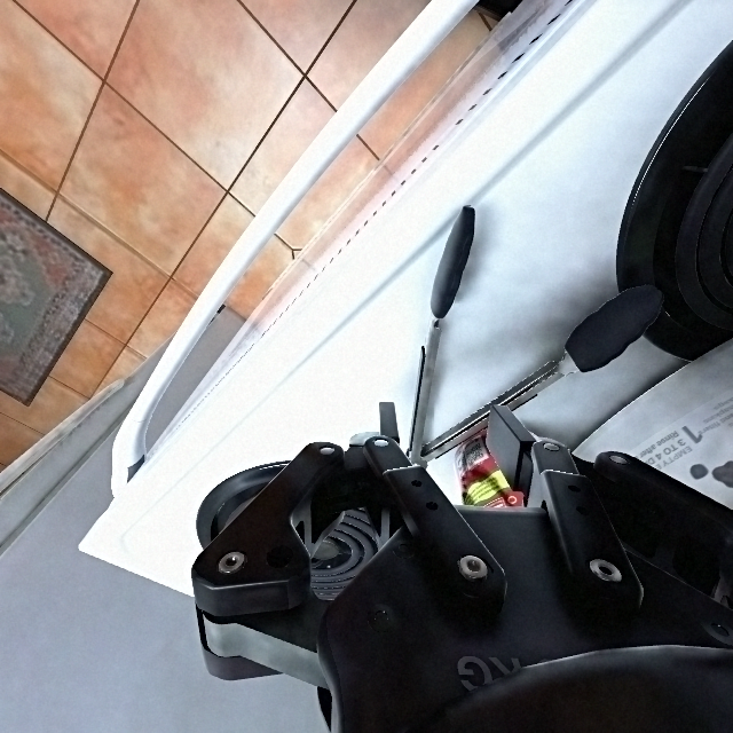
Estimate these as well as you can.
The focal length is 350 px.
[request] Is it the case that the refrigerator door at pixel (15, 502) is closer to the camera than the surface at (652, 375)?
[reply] no
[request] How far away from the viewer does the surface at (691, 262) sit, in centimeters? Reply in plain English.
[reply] The surface at (691, 262) lies at roughly 17.6 centimeters from the camera.
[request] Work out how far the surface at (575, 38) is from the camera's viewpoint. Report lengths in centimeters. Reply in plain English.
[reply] The camera is separated from the surface at (575, 38) by 13.9 centimeters.
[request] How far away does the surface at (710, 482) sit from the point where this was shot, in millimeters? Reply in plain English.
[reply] In camera coordinates, the surface at (710, 482) has a depth of 166 millimeters.
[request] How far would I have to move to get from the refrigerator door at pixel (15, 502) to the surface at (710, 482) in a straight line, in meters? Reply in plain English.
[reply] Going straight from the refrigerator door at pixel (15, 502) to the surface at (710, 482) covers 0.776 meters.
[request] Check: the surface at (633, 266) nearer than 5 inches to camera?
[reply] no
